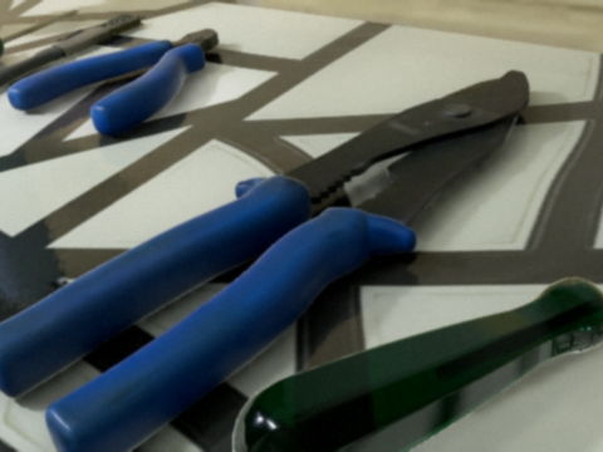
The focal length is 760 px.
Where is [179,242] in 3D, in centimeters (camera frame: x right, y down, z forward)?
(-3.6, 0.5, 22.3)

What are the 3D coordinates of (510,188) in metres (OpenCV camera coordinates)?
(0.073, -0.013, 0.265)

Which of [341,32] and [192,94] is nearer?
[192,94]

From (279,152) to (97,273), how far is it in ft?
0.381

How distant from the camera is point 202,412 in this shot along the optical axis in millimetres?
188

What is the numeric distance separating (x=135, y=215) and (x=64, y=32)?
0.275 metres

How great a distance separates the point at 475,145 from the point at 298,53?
0.162m

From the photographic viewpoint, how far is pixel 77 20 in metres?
0.523

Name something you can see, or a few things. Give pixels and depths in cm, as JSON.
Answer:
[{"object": "green handled screwdriver", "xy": [367, 413], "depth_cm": 15.5}, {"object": "blue handled pliers", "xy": [261, 290], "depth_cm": 20.1}, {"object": "blue handled cutters", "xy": [47, 89], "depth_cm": 37.9}, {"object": "black handled utensil", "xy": [116, 23], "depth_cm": 48.3}]

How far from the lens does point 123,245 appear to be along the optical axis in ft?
0.854

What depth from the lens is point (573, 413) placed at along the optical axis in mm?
176

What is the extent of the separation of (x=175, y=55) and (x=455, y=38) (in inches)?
5.84

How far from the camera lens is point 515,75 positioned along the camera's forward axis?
321 mm

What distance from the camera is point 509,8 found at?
39.5 cm

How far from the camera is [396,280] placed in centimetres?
22.7

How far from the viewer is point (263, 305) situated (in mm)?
197

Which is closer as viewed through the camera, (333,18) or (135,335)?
(135,335)

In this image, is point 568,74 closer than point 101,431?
No
